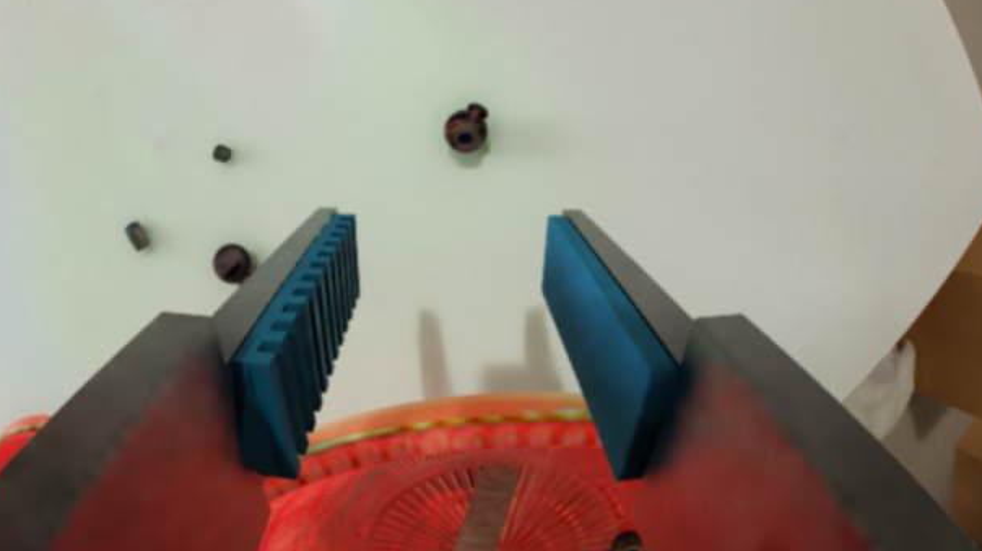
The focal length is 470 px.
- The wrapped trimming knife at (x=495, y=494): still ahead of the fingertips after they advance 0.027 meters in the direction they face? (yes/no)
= yes
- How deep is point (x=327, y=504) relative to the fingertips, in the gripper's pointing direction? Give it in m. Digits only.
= 0.050
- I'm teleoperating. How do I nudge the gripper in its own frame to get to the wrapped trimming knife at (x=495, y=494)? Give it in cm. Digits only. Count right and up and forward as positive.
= [1.8, -12.4, 4.4]
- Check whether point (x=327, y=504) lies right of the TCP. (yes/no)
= no
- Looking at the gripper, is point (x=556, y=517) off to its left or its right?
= right
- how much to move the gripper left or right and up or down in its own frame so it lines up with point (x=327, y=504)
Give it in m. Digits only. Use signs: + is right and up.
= [-0.054, -0.141]
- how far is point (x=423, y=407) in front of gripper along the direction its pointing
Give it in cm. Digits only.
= 0.5
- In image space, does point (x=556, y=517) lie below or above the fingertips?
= below
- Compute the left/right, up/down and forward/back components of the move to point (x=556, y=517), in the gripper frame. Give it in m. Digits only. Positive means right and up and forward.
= [0.049, -0.154, 0.051]
